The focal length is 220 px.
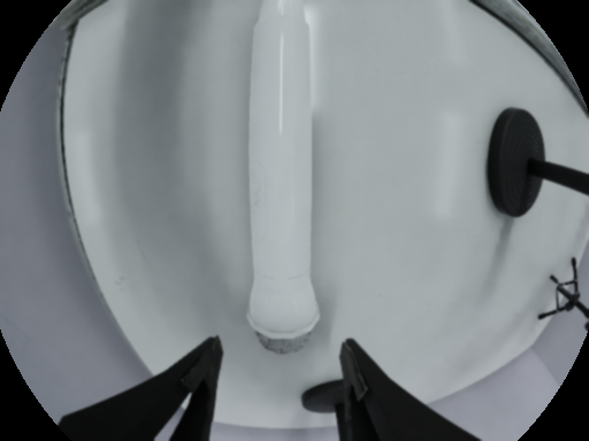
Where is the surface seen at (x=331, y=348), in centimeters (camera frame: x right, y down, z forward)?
(3.9, 13.5, 19.7)

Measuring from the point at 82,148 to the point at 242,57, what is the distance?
16.1cm

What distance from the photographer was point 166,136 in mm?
123

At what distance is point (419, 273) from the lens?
0.167 m

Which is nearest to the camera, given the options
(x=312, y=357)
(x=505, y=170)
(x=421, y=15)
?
(x=421, y=15)

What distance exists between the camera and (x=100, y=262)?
15.8cm

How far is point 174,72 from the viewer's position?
0.107 meters

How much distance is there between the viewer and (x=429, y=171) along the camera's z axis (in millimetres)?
135

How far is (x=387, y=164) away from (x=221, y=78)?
0.123 meters

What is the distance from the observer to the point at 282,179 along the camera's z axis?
9.9cm

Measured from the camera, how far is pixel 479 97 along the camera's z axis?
0.367ft

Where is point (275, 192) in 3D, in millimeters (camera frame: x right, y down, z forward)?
(-9, -13, 101)

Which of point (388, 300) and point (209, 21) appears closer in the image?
point (209, 21)

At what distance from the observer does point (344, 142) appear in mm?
129

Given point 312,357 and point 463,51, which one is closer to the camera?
point 463,51

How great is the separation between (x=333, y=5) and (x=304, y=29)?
0.052m

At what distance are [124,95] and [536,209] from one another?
44.4 centimetres
